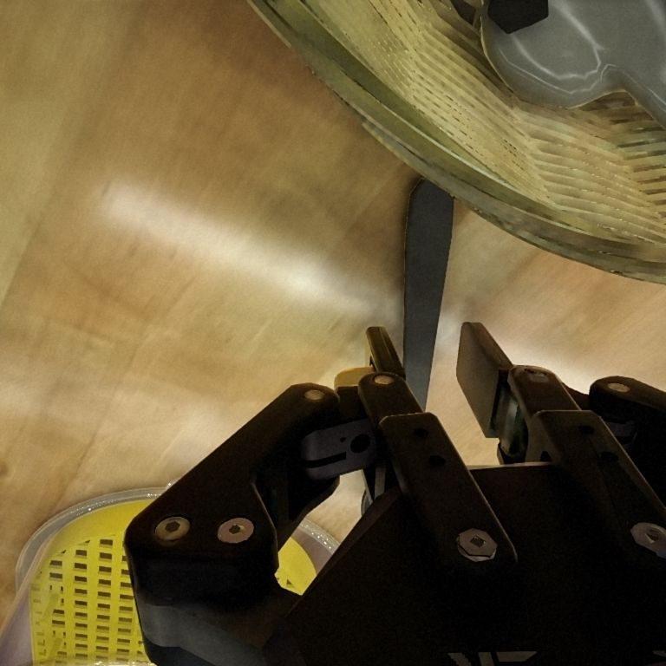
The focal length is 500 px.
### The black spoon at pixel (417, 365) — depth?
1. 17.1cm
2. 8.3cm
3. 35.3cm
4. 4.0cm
1.

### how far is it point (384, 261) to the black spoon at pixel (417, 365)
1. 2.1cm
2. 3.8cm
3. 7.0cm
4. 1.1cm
2.

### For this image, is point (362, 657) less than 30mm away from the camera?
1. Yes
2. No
2.

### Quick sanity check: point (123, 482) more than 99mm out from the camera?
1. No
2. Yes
2.

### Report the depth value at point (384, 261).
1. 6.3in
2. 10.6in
1.

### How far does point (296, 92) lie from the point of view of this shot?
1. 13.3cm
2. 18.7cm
1.

